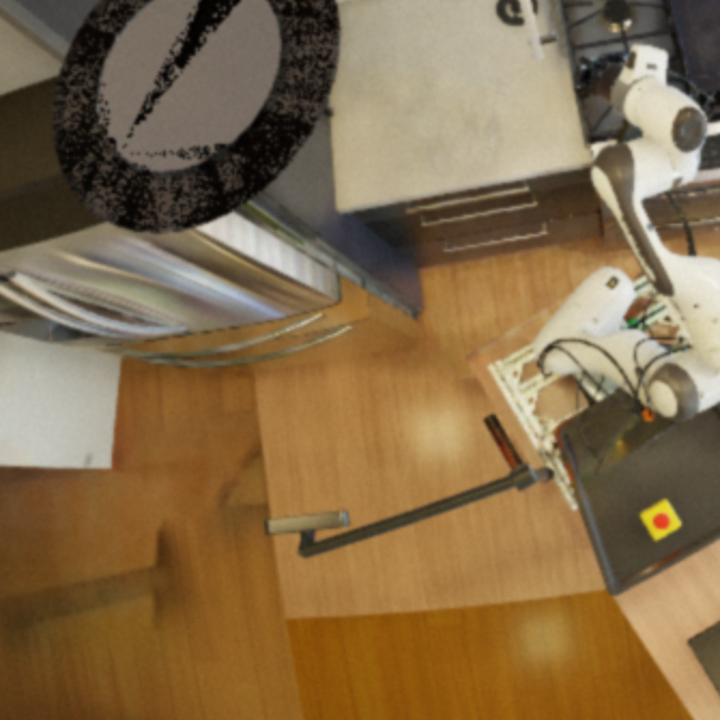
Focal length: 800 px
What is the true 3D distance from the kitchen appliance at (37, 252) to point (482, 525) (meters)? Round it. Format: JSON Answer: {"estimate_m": 1.9}
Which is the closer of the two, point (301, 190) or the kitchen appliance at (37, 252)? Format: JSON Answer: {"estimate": "kitchen appliance at (37, 252)"}
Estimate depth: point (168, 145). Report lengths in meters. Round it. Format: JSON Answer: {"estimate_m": 0.3}
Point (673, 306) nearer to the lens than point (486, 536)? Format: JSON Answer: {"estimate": true}
